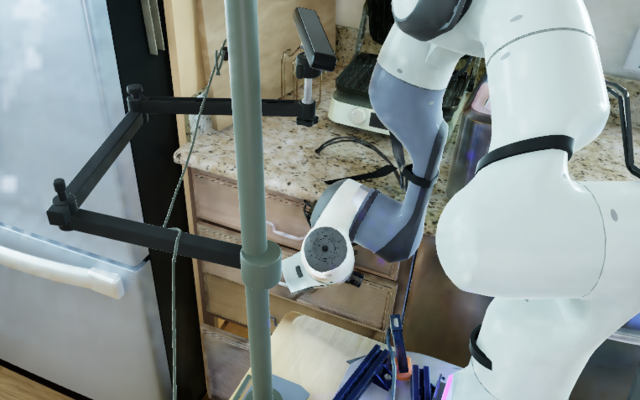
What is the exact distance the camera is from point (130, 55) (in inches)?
40.63

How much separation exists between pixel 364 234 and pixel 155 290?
63.2 cm

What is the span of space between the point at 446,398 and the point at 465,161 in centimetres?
45.3

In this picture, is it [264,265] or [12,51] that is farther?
[12,51]

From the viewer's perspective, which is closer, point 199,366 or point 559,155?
point 559,155

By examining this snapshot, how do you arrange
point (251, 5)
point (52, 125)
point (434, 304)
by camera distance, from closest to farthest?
point (251, 5), point (52, 125), point (434, 304)

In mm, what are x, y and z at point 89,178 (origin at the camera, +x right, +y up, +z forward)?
(-292, 28, 723)

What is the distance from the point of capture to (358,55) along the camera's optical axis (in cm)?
143.9

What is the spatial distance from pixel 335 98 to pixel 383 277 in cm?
41.5

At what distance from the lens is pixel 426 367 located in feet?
2.771

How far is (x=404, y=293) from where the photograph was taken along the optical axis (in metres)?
1.218

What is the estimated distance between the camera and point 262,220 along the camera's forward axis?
61.4 centimetres

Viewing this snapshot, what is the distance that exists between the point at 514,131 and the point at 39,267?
1141mm

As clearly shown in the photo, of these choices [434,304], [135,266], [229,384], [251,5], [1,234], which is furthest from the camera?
[229,384]

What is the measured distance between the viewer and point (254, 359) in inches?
29.09

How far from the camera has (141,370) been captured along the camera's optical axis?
1462 millimetres

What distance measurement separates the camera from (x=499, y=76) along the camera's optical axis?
0.577 m

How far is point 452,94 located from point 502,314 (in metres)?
0.794

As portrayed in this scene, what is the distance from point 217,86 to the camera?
1229 mm

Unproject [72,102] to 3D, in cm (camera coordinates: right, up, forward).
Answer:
(-44.5, 17.5, 102.6)

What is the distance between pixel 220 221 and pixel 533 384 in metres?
0.849

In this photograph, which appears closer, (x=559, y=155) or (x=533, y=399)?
(x=559, y=155)

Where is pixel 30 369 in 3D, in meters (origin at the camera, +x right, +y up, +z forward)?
(-0.868, -0.508, 1.710)
